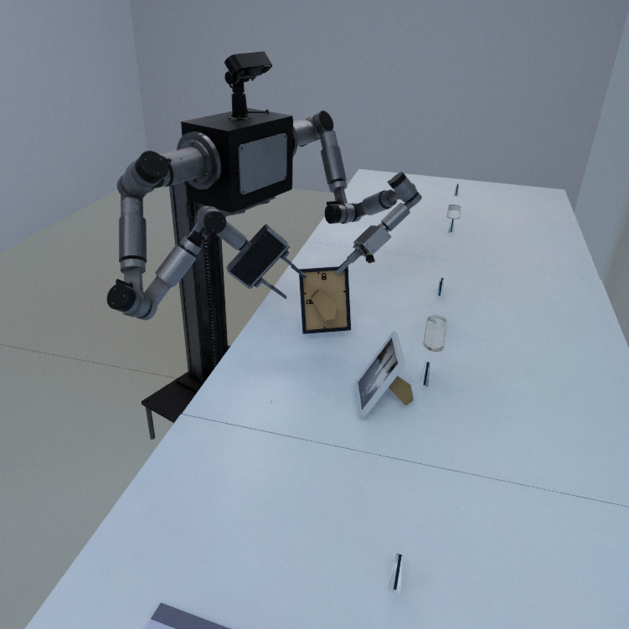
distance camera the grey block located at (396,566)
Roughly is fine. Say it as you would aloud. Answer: Forty-one inches
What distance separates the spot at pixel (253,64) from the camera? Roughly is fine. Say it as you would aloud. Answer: Sixty inches
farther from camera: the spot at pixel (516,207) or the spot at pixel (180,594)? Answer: The spot at pixel (516,207)
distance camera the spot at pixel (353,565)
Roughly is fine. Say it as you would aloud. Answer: Forty-three inches
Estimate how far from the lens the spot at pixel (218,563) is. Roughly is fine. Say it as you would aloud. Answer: Forty-three inches
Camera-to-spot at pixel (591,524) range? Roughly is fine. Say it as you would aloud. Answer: Forty-seven inches
